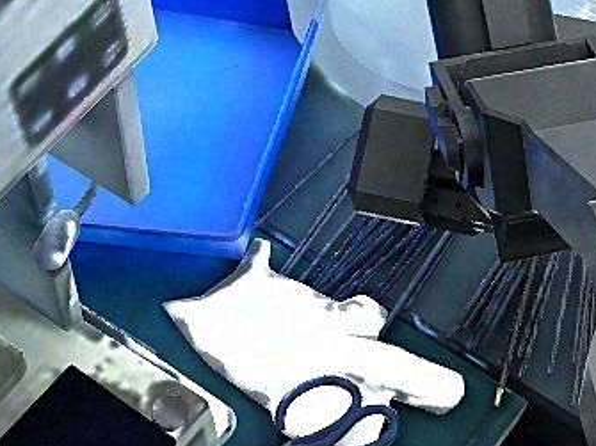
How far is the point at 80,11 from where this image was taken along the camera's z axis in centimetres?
74.2

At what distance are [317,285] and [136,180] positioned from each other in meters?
0.27

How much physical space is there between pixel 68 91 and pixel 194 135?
0.43m

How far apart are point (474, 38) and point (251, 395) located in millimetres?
276

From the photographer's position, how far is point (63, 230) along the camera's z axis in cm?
95.0

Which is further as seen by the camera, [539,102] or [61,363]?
[61,363]

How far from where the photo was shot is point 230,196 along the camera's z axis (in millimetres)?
1166

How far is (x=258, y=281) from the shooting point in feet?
3.69

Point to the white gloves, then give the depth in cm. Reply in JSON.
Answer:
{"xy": [278, 322], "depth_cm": 110.5}

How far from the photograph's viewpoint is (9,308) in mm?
1068

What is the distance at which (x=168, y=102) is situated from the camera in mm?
1208

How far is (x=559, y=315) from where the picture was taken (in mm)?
1109

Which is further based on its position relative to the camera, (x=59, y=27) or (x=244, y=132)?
(x=244, y=132)

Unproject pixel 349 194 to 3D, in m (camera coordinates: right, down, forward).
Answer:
(0.027, -0.015, 1.028)

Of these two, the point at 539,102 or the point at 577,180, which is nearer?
the point at 577,180

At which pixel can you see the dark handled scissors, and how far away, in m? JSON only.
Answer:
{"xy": [351, 414], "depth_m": 1.069}

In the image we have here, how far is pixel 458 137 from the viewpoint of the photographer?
0.84m

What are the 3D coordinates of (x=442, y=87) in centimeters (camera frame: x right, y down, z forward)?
(6.3, -5.9, 86.7)

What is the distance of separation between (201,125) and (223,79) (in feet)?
0.12
